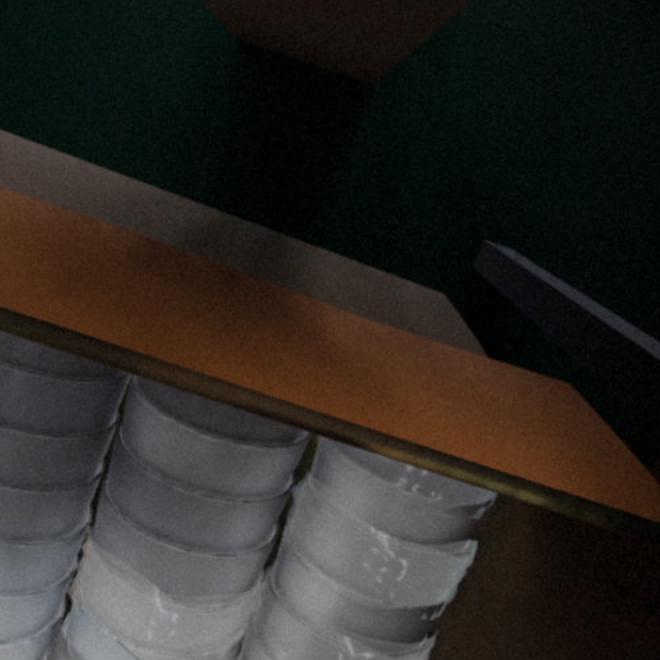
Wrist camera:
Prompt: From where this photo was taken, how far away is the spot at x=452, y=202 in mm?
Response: 938

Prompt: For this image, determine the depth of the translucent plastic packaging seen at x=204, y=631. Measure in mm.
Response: 547

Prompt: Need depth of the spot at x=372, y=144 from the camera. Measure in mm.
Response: 926

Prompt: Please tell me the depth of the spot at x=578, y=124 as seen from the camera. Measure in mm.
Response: 923

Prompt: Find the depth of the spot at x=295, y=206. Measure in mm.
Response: 938

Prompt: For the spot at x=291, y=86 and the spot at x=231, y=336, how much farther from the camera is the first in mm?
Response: 517

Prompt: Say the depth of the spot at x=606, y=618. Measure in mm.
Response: 410

